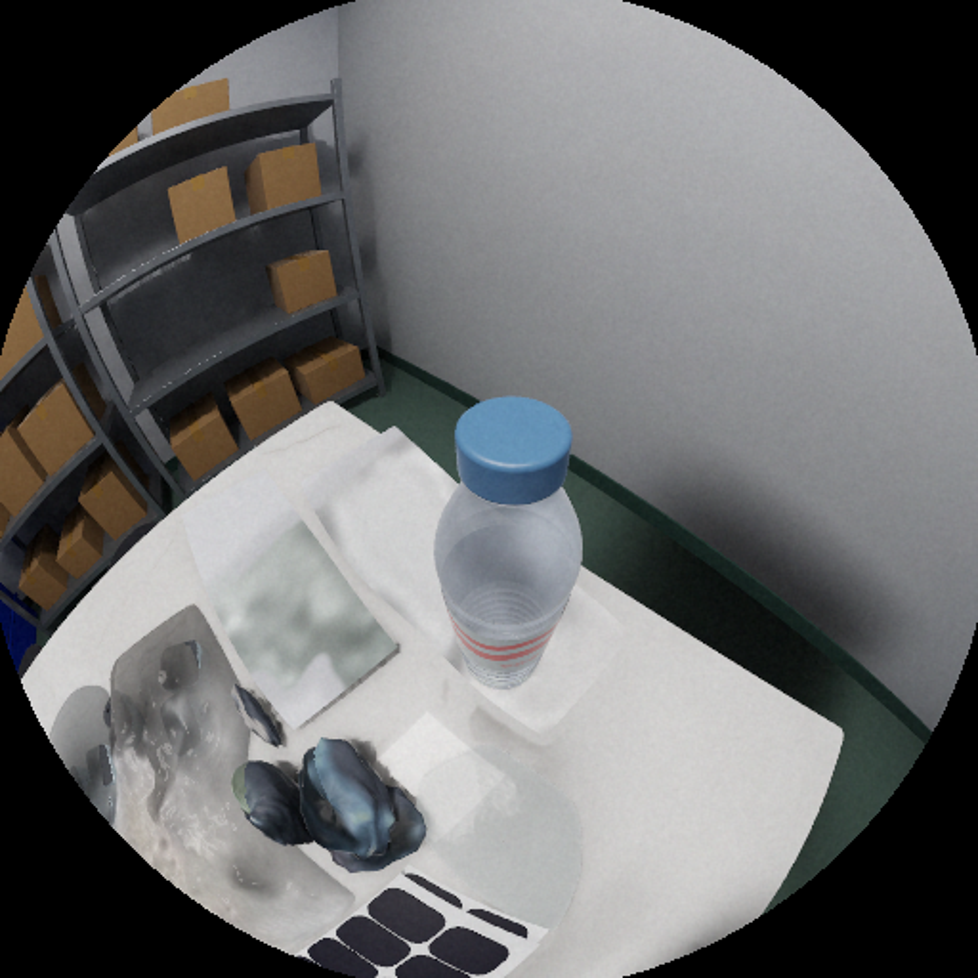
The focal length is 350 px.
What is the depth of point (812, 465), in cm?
64.6
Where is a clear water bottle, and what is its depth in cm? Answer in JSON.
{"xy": [505, 610], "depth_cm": 10.7}
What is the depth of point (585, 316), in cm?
97.3
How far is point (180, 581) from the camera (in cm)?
28.3
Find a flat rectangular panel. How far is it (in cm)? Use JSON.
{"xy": [255, 566], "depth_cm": 29.7}
